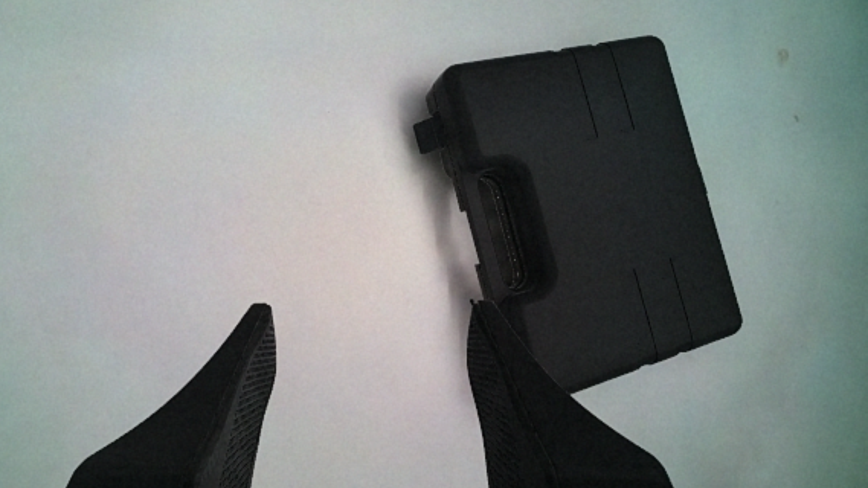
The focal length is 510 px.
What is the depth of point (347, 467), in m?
0.393
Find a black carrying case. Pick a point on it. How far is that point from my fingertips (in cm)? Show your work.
Where the fingertips would meet: at (372, 322), depth ≈ 15.6 cm
Black carrying case: at (614, 279), depth ≈ 40.1 cm
Ahead = object depth − fingertip depth = 40.1 − 15.6 = 24.5 cm
Right of the fingertips ≈ 18.6 cm
Down from the fingertips ≈ 0.1 cm
Distance = √(ahead² + right² + down²) = √(24.5² + 18.6² + 0.1²) = 30.8 cm
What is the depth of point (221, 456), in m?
0.104
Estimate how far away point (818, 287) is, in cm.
53.1
